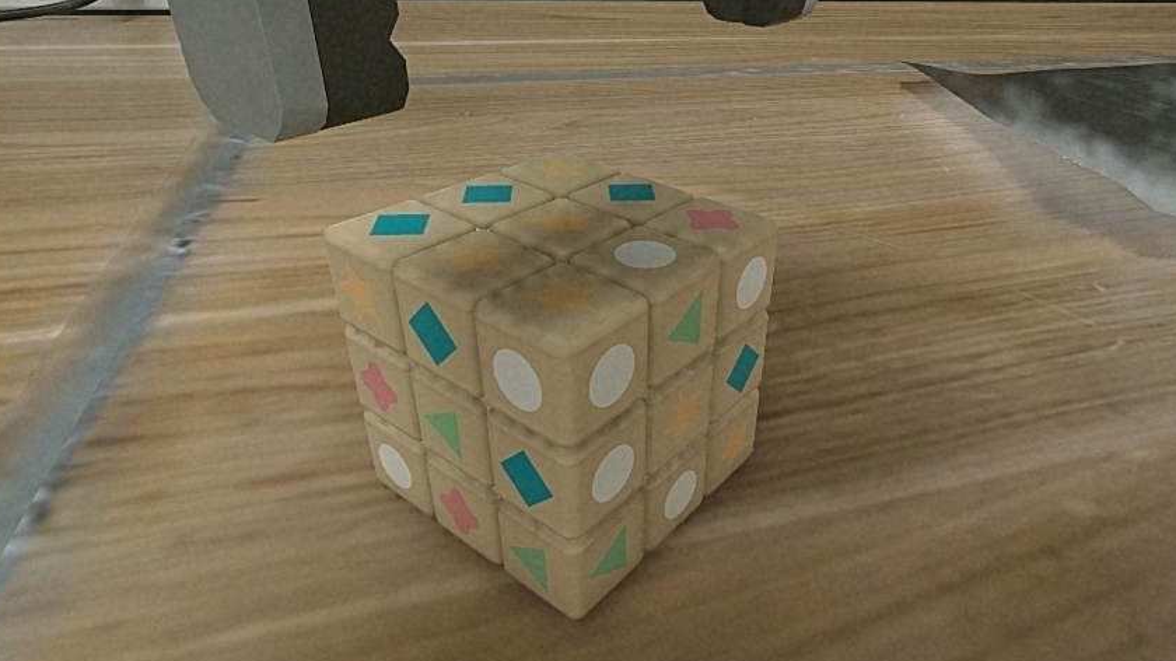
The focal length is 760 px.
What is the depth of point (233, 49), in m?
0.072
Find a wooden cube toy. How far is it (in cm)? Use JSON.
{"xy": [601, 422], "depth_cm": 11.1}
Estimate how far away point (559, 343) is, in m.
0.099
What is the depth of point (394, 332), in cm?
12.3
